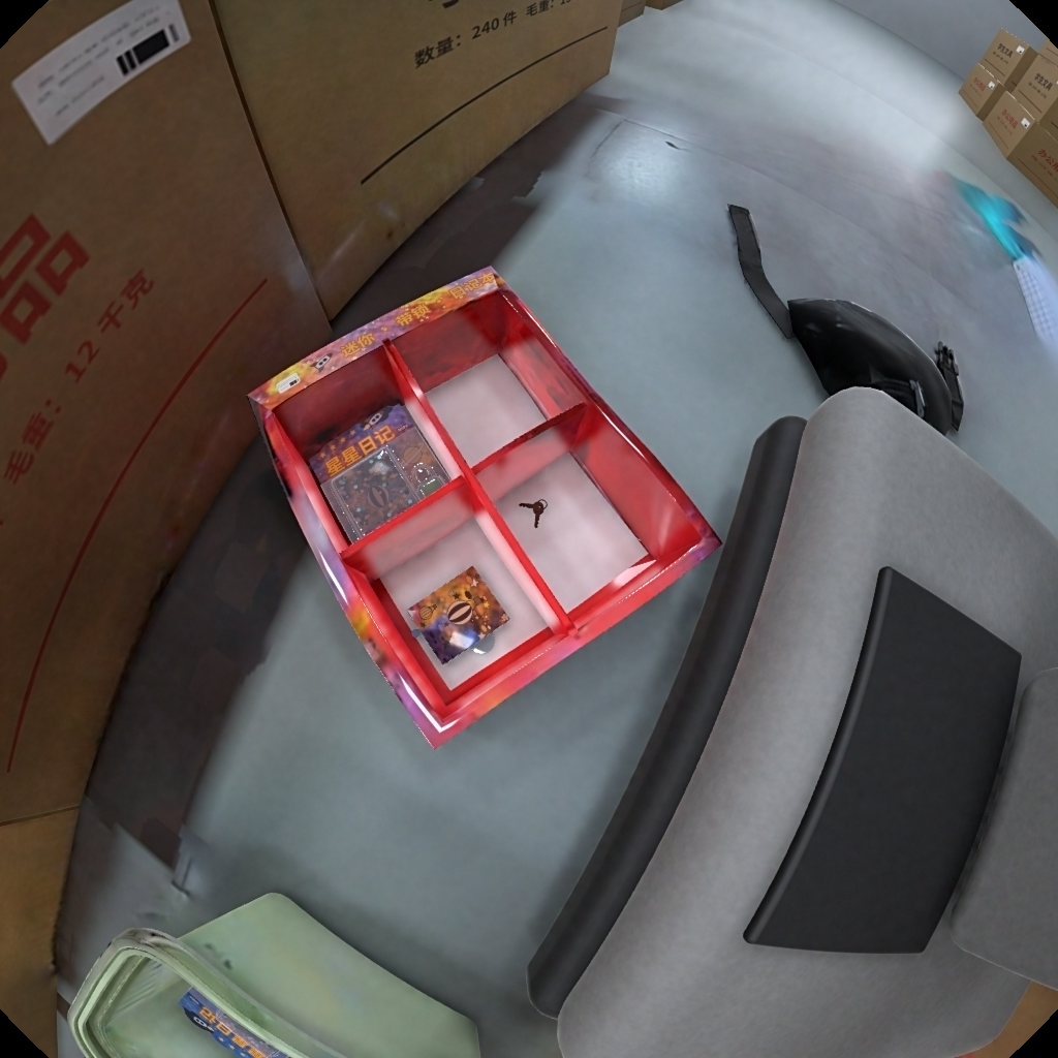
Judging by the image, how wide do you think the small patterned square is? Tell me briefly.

Roughly 6.5 centimetres.

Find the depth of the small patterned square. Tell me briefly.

Roughly 38.1 centimetres.

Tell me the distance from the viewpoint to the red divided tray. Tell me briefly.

Around 40.5 centimetres.

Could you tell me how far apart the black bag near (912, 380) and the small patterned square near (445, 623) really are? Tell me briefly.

Somewhere around 53.9 centimetres.

